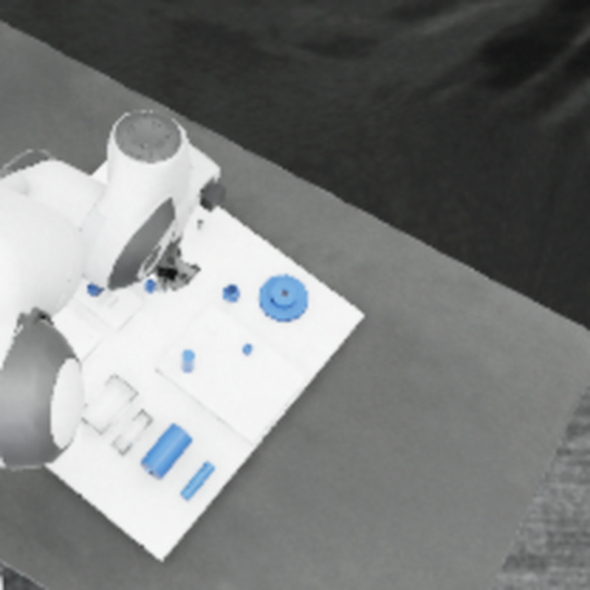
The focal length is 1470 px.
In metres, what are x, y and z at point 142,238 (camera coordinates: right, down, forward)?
(-0.152, -0.056, 1.468)

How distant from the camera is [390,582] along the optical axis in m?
1.71

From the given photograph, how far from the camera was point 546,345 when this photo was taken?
1.84 metres

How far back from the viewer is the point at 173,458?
171.1cm

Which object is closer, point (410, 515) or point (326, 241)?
point (410, 515)

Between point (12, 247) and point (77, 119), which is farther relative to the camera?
point (77, 119)

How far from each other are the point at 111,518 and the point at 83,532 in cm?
3.5

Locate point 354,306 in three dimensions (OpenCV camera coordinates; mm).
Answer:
(74, 13, 1841)

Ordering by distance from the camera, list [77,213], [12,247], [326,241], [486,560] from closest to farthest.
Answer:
[12,247]
[77,213]
[486,560]
[326,241]

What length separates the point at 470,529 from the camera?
1.74 meters

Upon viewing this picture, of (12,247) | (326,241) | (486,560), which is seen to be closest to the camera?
(12,247)

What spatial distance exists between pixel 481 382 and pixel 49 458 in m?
0.81

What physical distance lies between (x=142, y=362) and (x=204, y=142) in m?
0.32

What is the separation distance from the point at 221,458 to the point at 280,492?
0.08 meters

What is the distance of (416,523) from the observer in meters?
1.74

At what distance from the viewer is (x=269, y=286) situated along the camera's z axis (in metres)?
1.82

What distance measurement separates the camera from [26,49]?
6.406ft

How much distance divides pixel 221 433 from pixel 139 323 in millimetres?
170

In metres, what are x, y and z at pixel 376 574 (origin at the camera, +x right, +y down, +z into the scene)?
(0.093, 0.315, 1.711)

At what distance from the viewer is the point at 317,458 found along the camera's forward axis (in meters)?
1.76

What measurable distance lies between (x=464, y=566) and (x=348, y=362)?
0.28 metres

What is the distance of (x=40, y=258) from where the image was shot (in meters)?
1.19
